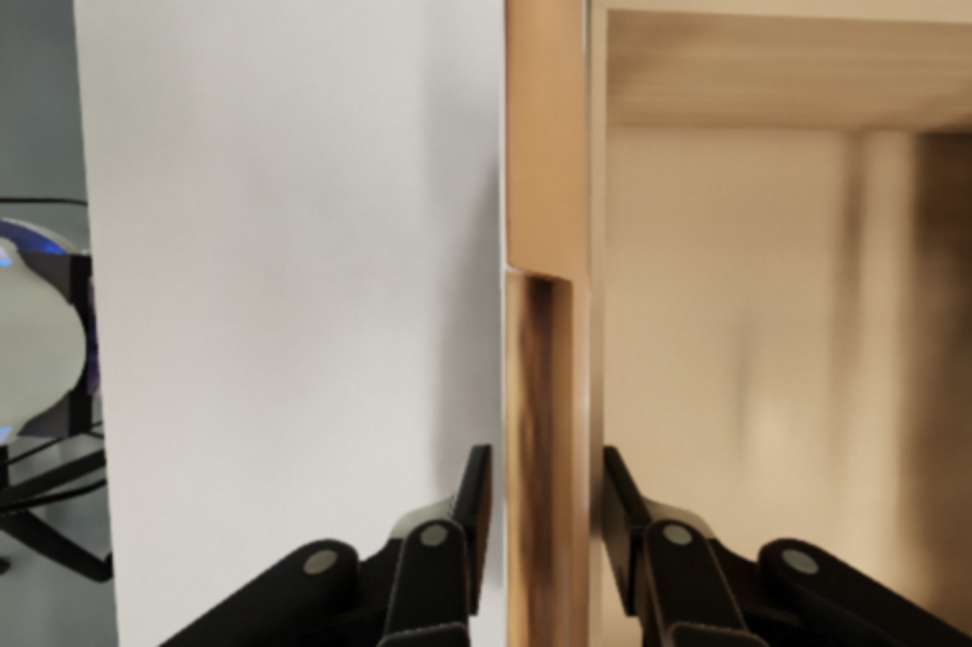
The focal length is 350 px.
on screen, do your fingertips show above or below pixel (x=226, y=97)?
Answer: The fingertips appear below pixel (x=226, y=97) in the photo.
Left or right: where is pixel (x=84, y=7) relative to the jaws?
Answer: Left.
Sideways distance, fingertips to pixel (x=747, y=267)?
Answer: 9.8 cm to the right, approximately.
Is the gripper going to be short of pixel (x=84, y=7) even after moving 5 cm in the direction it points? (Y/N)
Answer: Y
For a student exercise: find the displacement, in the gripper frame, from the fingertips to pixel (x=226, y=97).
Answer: 18.2 cm to the left, 16.8 cm up and 10.8 cm forward to get there.
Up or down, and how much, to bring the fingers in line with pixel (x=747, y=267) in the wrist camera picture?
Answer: Just 6.7 cm up.
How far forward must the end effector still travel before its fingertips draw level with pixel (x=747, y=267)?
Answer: Around 5.6 cm forward.
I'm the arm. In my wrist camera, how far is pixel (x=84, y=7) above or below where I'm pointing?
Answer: Target offset 21.6 cm up.
